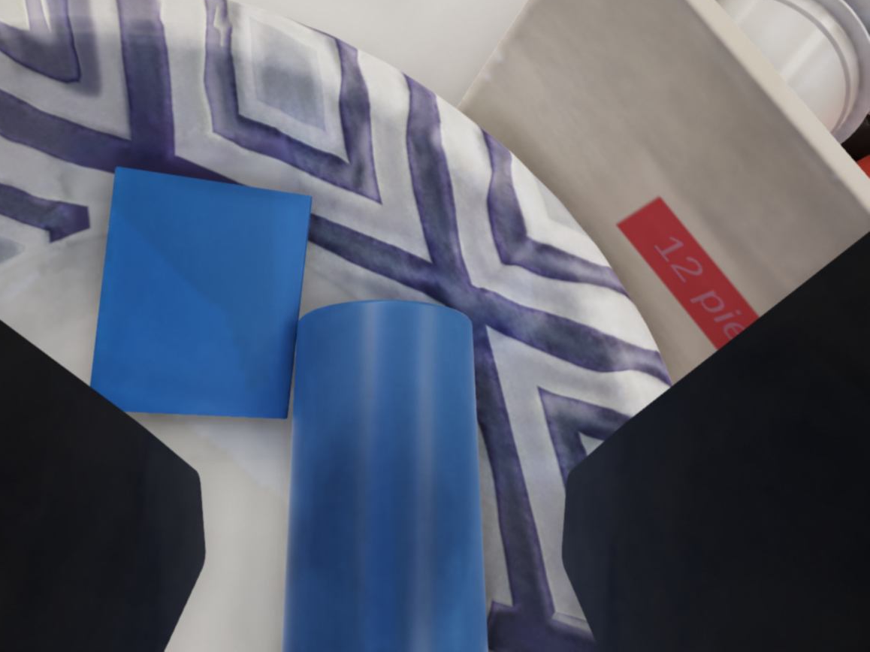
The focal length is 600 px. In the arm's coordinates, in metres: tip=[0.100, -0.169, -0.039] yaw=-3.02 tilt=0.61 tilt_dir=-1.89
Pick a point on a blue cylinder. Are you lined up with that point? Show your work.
Blue cylinder: at (402, 544)
Going straight down, the gripper lands at: (364, 510)
Error right in the image ≈ 0.005 m
Error up in the image ≈ -0.004 m
Image right, in the arm's axes = (cos(yaw), sin(yaw)) = (cos(-3.02), sin(-3.02)) = (-0.993, -0.121)
Image up, in the arm's axes = (-sin(yaw), cos(yaw)) = (0.121, -0.993)
Move = error right × image right + error up × image up = 0.005 × (-0.993, -0.121) + (-0.004) × (0.121, -0.993) = (-0.005, 0.003) m
Goal = tip + move = (0.100, -0.169) + (-0.005, 0.003) = (0.095, -0.166) m
Distance to move = √((-0.005)² + 0.003²) = 0.006 m
Lined up (within 0.02 m)? 0.006 < 0.02, so yes
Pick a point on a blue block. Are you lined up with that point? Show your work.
Blue block: at (189, 255)
Going straight down, the gripper lands at: (364, 510)
Error right in the image ≈ -0.027 m
Error up in the image ≈ 0.038 m
Image right, in the arm's axes = (cos(yaw), sin(yaw)) = (cos(-3.02), sin(-3.02)) = (-0.993, -0.121)
Image up, in the arm's axes = (-sin(yaw), cos(yaw)) = (0.121, -0.993)
Move = error right × image right + error up × image up = -0.027 × (-0.993, -0.121) + 0.038 × (0.121, -0.993) = (0.031, -0.034) m
Goal = tip + move = (0.100, -0.169) + (0.031, -0.034) = (0.131, -0.203) m
Distance to move = √(0.031² + (-0.034)²) = 0.046 m
Lined up (within 0.02 m)? 0.046 ≥ 0.02, so no
